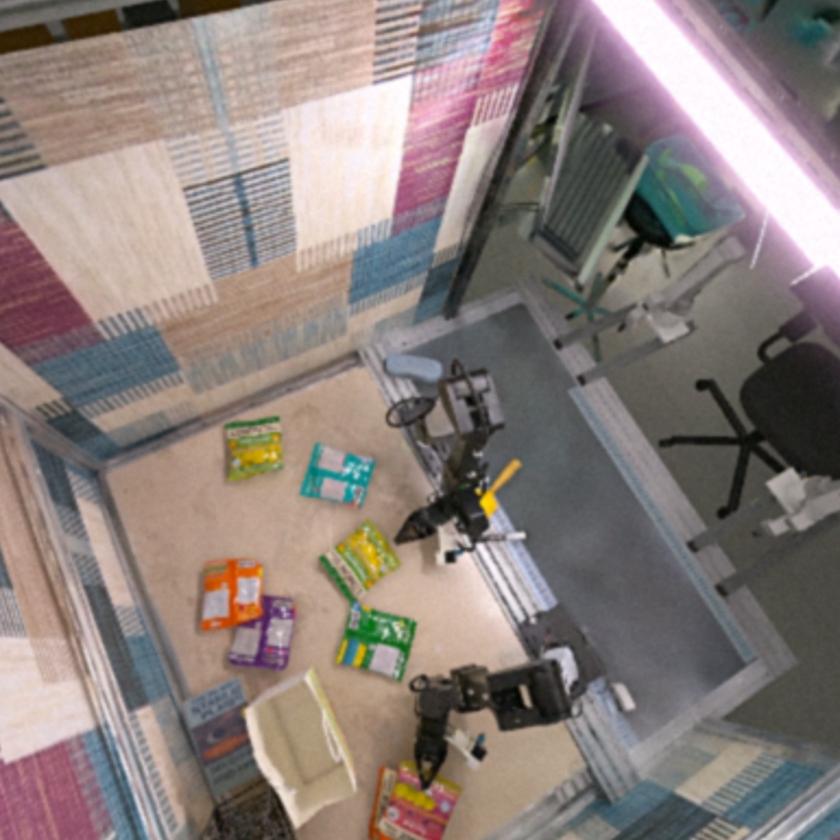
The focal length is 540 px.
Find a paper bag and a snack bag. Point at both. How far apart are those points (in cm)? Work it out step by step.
Paper bag: at (308, 762), depth ≈ 114.5 cm
Snack bag: at (404, 812), depth ≈ 107.2 cm
Offset across the image ≈ 21.0 cm
Depth offset = 114.5 − 107.2 = 7.3 cm
Distance = √(offset across the image² + depth offset²) = √(21.0² + 7.3²) = 22.2 cm
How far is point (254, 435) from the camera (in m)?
1.329
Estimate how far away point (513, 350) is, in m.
1.534
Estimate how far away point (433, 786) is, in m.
1.098
